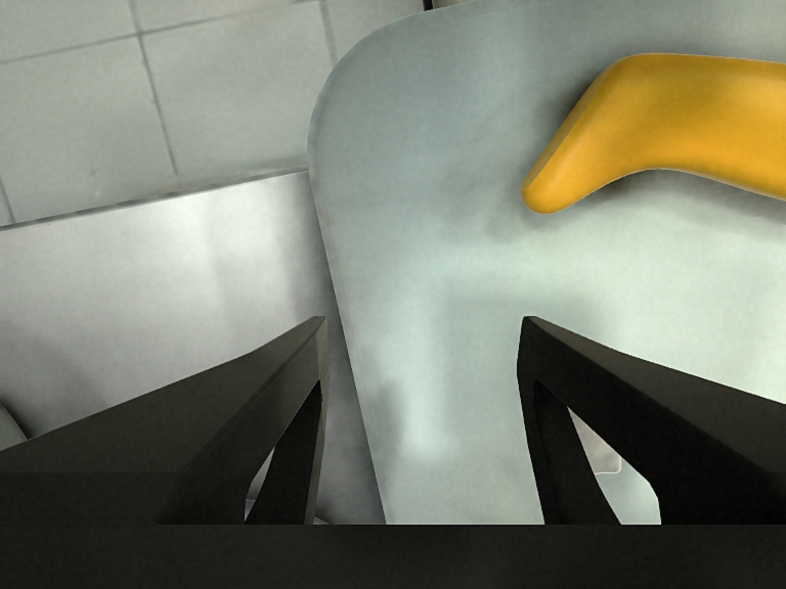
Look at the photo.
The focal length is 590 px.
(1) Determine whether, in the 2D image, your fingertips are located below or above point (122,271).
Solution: Below
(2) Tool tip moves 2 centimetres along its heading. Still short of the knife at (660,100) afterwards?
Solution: Yes
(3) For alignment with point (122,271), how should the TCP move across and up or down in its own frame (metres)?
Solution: Left: 0.097 metres; down: 0.020 metres
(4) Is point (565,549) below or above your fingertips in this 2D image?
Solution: Below
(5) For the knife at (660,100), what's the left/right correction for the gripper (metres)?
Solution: Right: 0.056 metres
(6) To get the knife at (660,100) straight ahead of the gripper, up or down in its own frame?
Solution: Up
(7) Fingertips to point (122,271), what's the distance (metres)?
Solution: 0.122 metres
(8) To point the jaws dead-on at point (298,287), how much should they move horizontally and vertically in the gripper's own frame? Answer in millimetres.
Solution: Left: 38 millimetres; down: 25 millimetres
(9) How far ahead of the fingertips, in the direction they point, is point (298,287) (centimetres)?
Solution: 7.1 centimetres
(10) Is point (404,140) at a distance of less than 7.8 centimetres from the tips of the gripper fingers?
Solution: Yes
